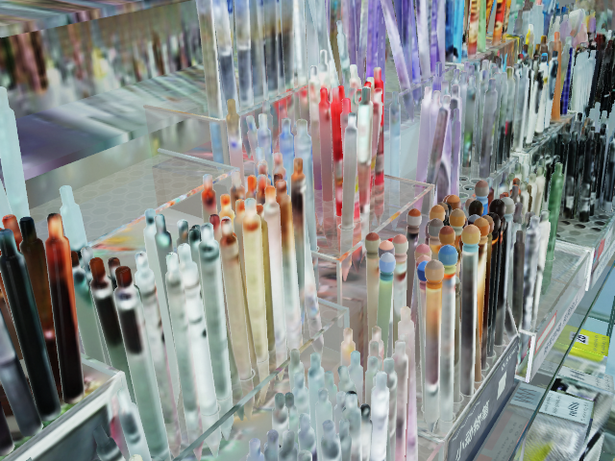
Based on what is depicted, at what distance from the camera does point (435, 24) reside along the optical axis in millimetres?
685

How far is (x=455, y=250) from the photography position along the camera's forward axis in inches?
17.78

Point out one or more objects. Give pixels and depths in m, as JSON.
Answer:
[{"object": "beige pen", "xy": [238, 326], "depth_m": 0.408}]

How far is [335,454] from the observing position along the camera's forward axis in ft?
1.232

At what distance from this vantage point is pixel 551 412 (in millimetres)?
828

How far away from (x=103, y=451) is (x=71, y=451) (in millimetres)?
17

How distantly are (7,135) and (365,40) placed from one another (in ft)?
1.341

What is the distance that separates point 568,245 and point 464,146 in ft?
0.545

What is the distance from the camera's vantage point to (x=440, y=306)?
0.451 m

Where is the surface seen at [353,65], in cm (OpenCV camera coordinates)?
(3.9, -14.0, 57.0)

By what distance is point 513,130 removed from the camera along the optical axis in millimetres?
748

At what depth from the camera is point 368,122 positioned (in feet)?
1.692

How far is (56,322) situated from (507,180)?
1.538 feet

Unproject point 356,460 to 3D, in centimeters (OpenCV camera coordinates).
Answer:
(2.9, 13.6, 39.7)

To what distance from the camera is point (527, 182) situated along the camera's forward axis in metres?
0.637

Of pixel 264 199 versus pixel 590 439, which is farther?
pixel 590 439

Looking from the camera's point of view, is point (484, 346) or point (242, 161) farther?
point (484, 346)
